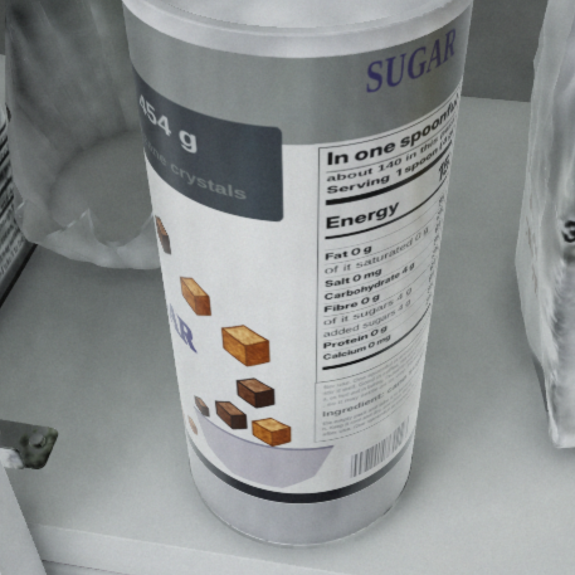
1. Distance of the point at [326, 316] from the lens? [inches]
I'd estimate 8.4 inches.
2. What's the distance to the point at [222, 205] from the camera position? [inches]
Looks like 7.7 inches.
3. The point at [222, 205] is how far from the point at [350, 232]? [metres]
Close to 0.029 metres.
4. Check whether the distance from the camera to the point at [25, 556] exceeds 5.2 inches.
yes
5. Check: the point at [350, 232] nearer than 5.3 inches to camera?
no
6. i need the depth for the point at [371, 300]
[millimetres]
Approximately 214 millimetres.
